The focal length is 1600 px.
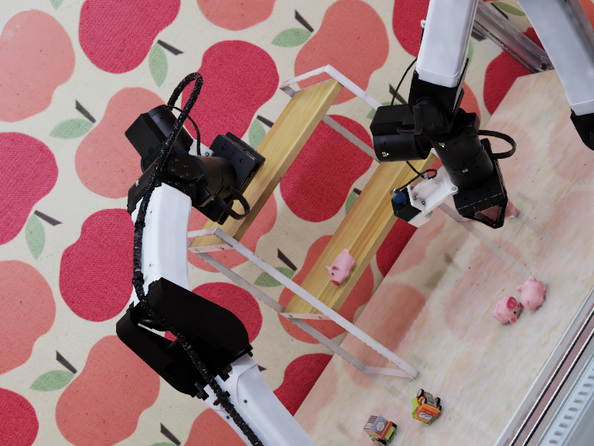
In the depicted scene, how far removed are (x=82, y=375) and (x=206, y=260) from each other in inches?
11.97

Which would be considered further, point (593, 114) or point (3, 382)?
point (3, 382)

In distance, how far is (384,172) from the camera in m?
2.419

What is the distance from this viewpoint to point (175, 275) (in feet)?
6.057

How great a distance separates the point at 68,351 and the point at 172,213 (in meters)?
0.653

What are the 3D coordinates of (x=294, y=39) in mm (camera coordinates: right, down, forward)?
(-4, -302, 2641)

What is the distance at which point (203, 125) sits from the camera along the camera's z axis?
259.3 centimetres

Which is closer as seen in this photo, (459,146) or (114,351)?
(459,146)

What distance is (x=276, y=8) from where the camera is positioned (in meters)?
2.632

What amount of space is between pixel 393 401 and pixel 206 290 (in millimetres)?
440

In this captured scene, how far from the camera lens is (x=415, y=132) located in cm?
198.9

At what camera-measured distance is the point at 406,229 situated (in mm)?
2681

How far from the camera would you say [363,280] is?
265.4 centimetres

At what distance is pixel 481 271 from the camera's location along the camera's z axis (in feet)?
7.562

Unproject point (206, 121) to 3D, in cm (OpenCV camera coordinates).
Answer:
(-14.7, -16.5, 259.5)

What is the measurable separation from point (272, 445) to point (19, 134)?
90.7 centimetres

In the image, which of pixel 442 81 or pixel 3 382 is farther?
pixel 3 382
